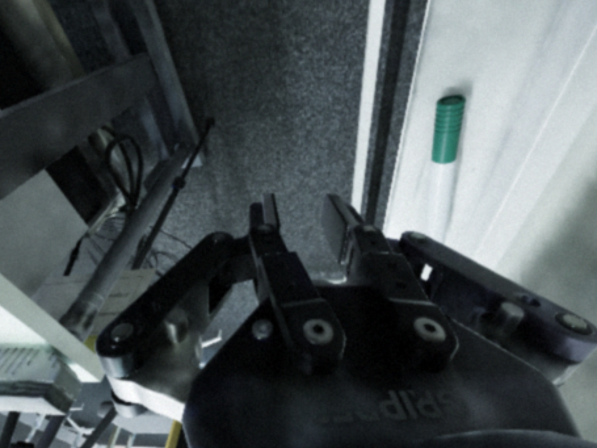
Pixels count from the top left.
- nearer of the spot at pixel (249, 364) and the marker @ (432, 227): the spot at pixel (249, 364)
- range to the spot at pixel (377, 294): 86 mm
- distance to the spot at pixel (255, 170) minus distance to the spot at pixel (348, 347): 899 mm
- closest between the spot at pixel (290, 259) and the spot at pixel (1, 40): the spot at pixel (290, 259)
